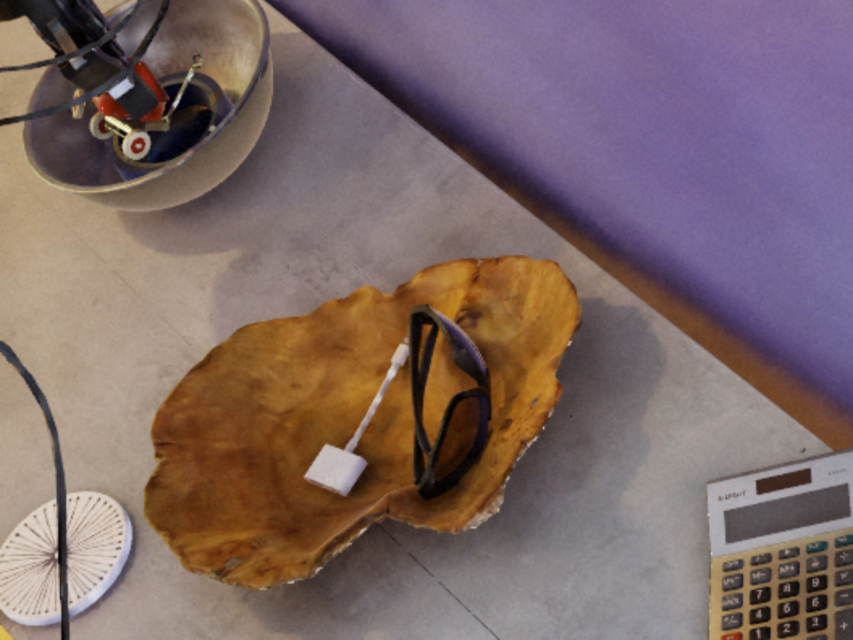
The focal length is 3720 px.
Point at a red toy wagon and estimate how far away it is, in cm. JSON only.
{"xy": [139, 141], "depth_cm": 257.1}
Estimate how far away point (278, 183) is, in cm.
262.0
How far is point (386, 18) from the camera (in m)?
2.51
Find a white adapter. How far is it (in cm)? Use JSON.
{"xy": [341, 472], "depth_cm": 237.8}
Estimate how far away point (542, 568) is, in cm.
227.9
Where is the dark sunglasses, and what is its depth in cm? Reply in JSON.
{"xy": [454, 430], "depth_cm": 230.3}
